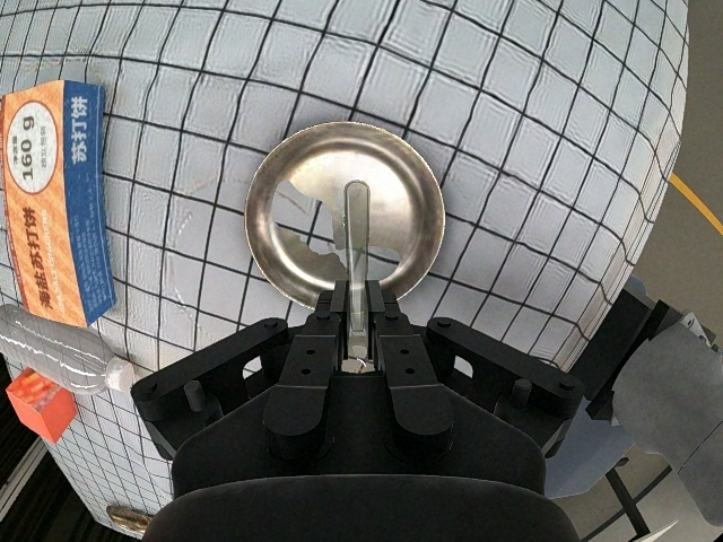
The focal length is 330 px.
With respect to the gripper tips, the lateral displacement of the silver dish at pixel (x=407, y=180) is 0.035 meters right.
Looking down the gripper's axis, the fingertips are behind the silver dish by 0.088 meters.
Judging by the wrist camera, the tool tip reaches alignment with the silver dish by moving up.
